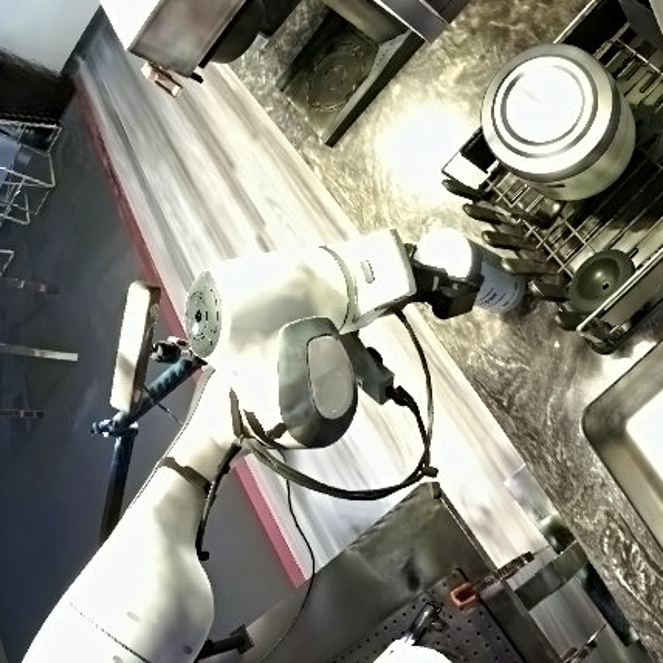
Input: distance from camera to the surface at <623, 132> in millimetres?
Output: roughly 581 millimeters
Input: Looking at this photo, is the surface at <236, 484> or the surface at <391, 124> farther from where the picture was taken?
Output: the surface at <236, 484>
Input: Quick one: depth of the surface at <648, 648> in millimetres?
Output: roughly 654 millimeters
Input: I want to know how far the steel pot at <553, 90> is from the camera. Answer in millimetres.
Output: roughly 593 millimeters
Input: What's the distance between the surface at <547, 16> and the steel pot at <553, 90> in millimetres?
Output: roughly 359 millimeters
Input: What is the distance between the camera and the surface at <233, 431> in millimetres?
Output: roughly 556 millimeters
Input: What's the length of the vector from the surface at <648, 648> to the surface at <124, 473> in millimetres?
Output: roughly 841 millimeters
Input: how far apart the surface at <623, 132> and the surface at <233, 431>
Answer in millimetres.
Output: roughly 507 millimeters
